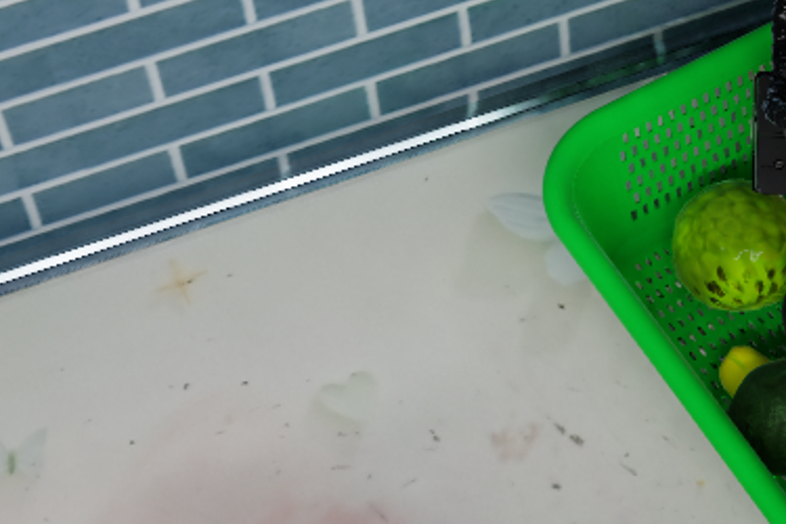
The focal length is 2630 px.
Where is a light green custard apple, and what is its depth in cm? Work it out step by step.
Position in the image: (747, 248)
Opposite edges: (690, 199), (785, 294)
Size in pixels = √((785 - 690)² + (294 - 199)²) = 134 px
Real size ≈ 7.6 cm
Depth = focal length · real size / size in pixels = 2630 · 7.6 / 134 = 149.2 cm
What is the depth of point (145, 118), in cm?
154.2
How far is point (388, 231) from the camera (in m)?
1.577
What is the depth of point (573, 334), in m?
1.524
